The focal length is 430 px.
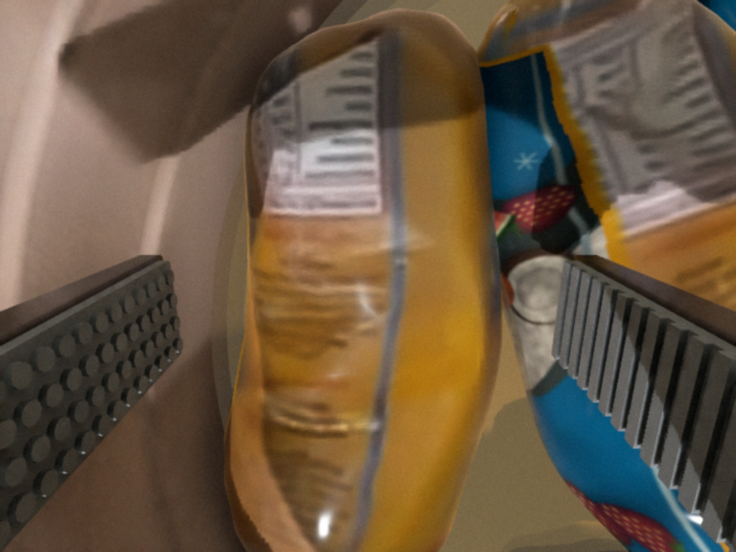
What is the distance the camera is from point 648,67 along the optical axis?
10.9 cm

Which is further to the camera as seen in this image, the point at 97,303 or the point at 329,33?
the point at 329,33

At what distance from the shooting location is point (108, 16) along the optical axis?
0.097m

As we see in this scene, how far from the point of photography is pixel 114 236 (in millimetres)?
119

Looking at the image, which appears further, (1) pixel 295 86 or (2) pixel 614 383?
(1) pixel 295 86

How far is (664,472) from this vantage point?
59 millimetres

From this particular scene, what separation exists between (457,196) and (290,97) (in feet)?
0.183

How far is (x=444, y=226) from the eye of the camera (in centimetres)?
12.4

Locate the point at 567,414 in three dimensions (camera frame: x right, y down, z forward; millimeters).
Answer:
(62, 43, 133)

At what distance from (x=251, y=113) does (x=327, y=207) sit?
1.68 inches

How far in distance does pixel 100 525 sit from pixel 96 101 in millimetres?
108

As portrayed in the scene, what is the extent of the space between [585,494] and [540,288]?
0.068 meters

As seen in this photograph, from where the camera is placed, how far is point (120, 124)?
4.36 inches

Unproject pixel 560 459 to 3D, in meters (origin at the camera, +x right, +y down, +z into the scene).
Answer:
(0.063, 0.060, 0.142)

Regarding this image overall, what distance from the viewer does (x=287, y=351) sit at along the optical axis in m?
0.135

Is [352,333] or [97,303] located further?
[352,333]

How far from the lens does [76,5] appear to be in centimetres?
9.1

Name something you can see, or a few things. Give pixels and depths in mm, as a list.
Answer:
- food packet (401,301): 126 mm
